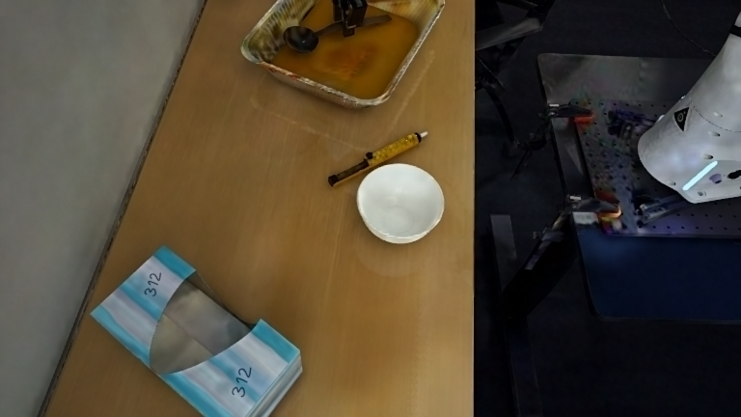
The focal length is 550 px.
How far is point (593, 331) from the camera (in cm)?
162.8
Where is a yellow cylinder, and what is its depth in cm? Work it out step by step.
Location: (368, 161)
Edge pixels: (328, 181), (416, 136)
Span in the image = sqrt((416 - 328)^2 + (181 - 136)^2) = 99 px
Physical span: about 16.9 cm
Distance = focal length * physical span / span in the image = 550 * 16.9 / 99 = 93.9 cm
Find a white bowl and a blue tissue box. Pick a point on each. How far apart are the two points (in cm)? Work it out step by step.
White bowl: pixel (404, 210), depth: about 85.2 cm
Blue tissue box: pixel (249, 366), depth: about 63.0 cm
Offset in the image plane: about 25.9 cm
Depth offset = 85.2 - 63.0 = 22.2 cm
Distance = sqrt(offset in the image plane^2 + depth offset^2) = sqrt(25.9^2 + 22.2^2) = 34.1 cm
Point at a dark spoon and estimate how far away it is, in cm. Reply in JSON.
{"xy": [296, 41], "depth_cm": 102.3}
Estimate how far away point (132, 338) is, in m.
0.64
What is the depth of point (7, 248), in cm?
62.5
